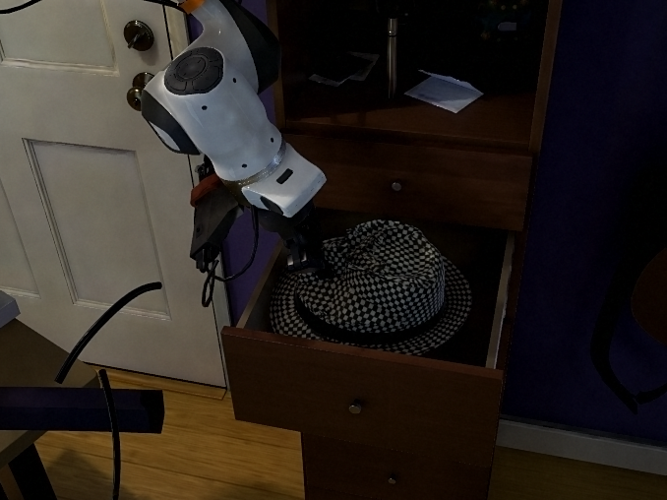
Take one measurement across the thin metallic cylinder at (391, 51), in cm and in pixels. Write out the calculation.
Real size ≈ 12.3 cm
Edges: (391, 98), (392, 14)
Size in pixels = sqrt((392 - 391)^2 + (98 - 14)^2) = 84 px
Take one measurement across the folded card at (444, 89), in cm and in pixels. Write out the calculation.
Real size ≈ 4.4 cm
Edges: (439, 106), (450, 76)
Size in pixels = sqrt((450 - 439)^2 + (106 - 76)^2) = 32 px
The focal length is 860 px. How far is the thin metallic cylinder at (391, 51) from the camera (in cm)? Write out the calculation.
Depth = focal length * real size / size in pixels = 860 * 12.3 / 84 = 125.9 cm
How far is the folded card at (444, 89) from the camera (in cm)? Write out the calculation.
Depth = focal length * real size / size in pixels = 860 * 4.4 / 32 = 118.3 cm
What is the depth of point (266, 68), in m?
1.005
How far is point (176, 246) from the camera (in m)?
2.021
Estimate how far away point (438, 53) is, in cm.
134.2
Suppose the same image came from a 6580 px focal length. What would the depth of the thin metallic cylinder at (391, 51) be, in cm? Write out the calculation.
Depth = focal length * real size / size in pixels = 6580 * 12.3 / 84 = 963.5 cm
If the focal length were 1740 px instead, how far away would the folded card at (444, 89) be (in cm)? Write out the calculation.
Depth = focal length * real size / size in pixels = 1740 * 4.4 / 32 = 239.3 cm
